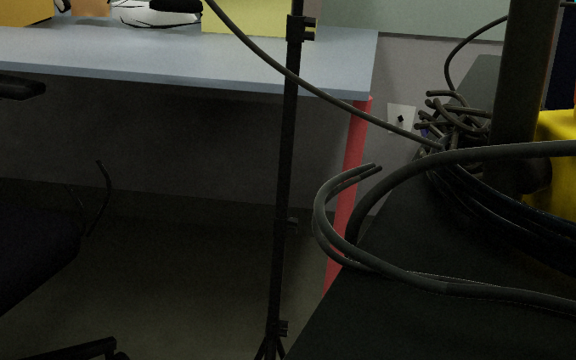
Camera distance of the office chair at (18, 250) (m)? No need to be exact.

About 0.94 m

If you measured from the camera, would the point at (556, 285) or the thick black cable at (351, 235) be closer?

The point at (556, 285)

which one closer to camera, the point at (397, 295) or the point at (262, 329)?

The point at (397, 295)

How far is the point at (290, 270) from where the picture was taken (m)? No need to be exact.

About 1.81 m

